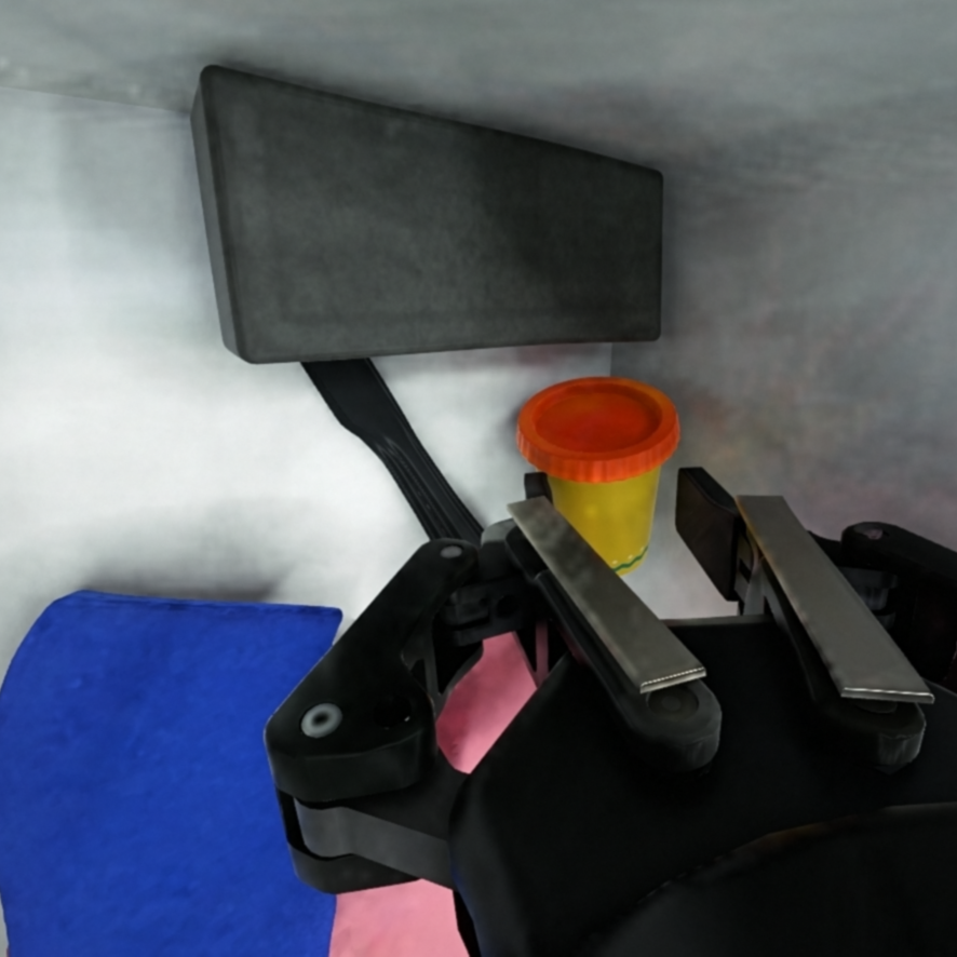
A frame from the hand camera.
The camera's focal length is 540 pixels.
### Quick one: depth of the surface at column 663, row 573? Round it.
~20 cm

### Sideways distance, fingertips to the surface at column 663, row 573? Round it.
3 cm right

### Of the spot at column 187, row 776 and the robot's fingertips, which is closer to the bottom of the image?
the spot at column 187, row 776

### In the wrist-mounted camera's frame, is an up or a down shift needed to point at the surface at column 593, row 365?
up

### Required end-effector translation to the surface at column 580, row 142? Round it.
1 cm left; 10 cm up; 1 cm forward

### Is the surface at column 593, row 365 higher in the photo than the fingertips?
yes

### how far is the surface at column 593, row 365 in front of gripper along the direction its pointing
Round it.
~4 cm

